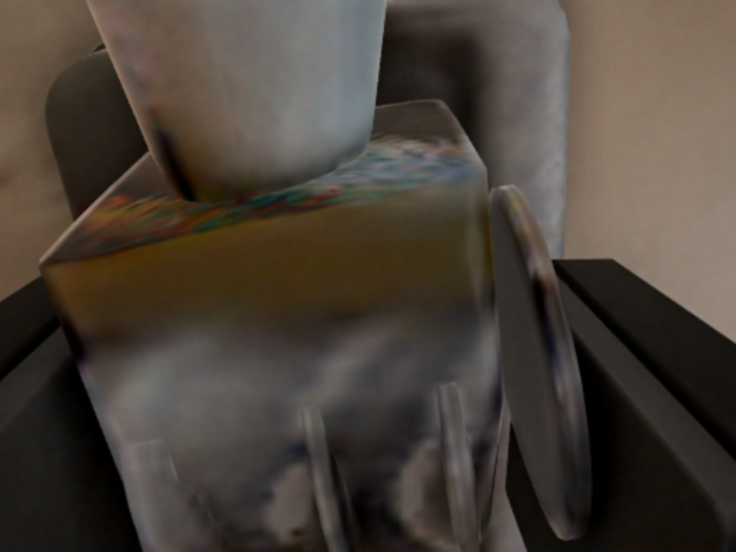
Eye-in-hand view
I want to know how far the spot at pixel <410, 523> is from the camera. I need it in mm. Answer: 48
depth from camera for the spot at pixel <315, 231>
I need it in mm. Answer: 37
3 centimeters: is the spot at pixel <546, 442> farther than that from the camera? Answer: Yes
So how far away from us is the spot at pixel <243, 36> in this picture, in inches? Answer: 1.4
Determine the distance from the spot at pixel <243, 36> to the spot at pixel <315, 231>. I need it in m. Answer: 0.012
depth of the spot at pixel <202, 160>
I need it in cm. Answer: 4.0
